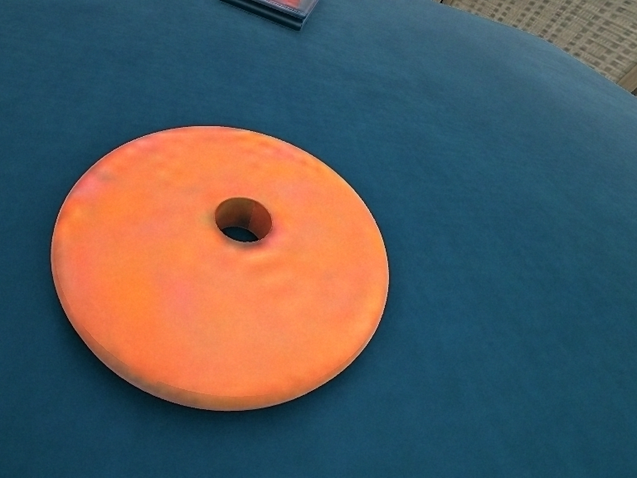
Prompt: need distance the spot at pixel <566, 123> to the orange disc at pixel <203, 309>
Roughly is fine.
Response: 34 cm

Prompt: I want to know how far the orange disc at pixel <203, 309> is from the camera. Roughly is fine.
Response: 6 cm

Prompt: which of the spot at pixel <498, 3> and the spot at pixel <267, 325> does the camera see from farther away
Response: the spot at pixel <498, 3>

